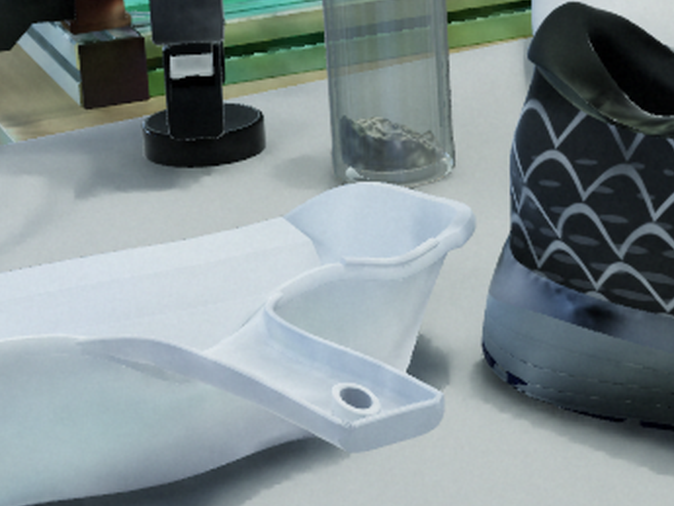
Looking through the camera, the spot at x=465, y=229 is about 29.8 inches away.
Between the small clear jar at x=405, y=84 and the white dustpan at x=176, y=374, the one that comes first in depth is the white dustpan.
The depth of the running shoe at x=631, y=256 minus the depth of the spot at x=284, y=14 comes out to -31.7 inches.
